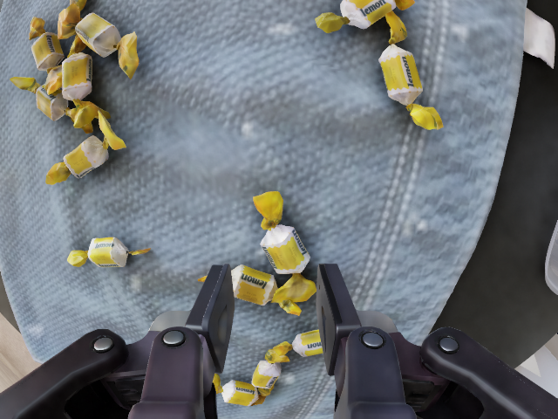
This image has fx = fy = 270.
Which way, and how far, should the hand shift sideways to be centered on the sweet at 406,84? Roughly is fine.
0.05 metres to the right
Please estimate the fingertips' distance from the point at 245,262. Roughly is fine.
0.03 metres
In this wrist-cam shot, is the point at 169,8 on the left or the right side of the fingers?
left
whats the distance gripper tips -> the point at 263,99
Roughly is fine.
0.07 metres
Tell me the distance from the viewpoint to the point at 169,8. Roughly is fine.
0.10 metres
